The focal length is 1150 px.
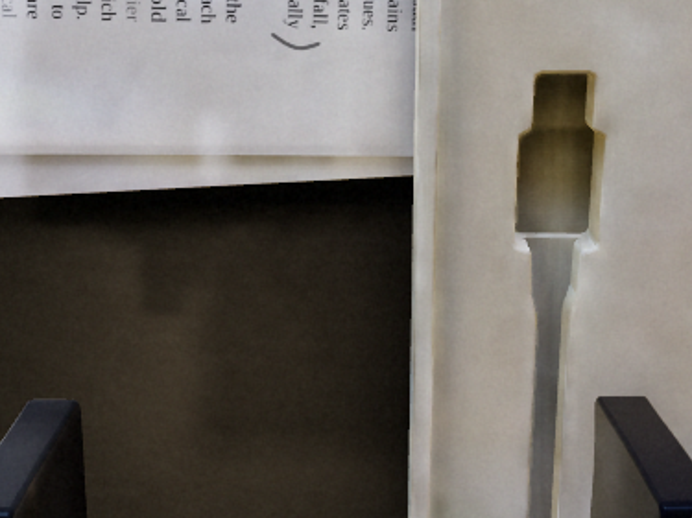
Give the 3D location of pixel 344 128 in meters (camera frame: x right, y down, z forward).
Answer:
(0.000, -0.023, 0.199)

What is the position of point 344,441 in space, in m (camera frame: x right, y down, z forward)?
(0.000, 0.034, 0.219)

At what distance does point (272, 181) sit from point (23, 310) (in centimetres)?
5.3

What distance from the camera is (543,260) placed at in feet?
0.650

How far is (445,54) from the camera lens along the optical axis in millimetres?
181

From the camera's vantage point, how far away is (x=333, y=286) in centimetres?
21.1

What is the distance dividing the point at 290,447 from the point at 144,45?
0.080 metres

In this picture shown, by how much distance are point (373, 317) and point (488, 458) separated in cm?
3.2

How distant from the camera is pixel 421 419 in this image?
0.647 feet

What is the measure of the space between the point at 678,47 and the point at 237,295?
8.8 centimetres

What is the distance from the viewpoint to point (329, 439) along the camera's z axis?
219 millimetres

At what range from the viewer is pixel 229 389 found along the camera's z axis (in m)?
0.217

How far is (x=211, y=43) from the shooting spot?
0.643 feet

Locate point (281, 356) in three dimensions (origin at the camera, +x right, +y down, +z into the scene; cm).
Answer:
(-1.2, 1.8, 21.5)

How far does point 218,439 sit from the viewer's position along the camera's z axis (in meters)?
0.220

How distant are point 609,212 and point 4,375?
0.115 metres

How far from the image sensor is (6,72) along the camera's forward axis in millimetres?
198
